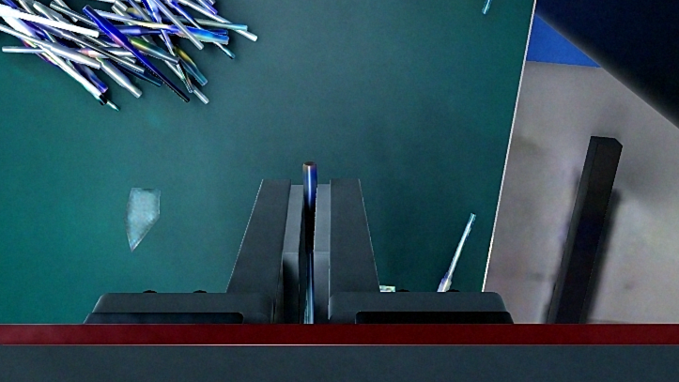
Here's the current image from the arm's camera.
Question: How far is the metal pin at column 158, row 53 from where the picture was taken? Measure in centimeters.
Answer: about 31.4 centimeters

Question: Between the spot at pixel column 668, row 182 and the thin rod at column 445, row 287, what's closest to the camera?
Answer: the thin rod at column 445, row 287

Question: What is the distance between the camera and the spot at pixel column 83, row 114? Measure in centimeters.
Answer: about 33.8 centimeters

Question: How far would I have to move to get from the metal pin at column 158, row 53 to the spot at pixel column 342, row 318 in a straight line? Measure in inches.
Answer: about 8.3 inches

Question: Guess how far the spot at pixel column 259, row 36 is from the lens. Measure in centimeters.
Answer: about 32.7 centimeters

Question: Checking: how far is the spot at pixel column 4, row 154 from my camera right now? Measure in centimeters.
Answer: about 34.4 centimeters

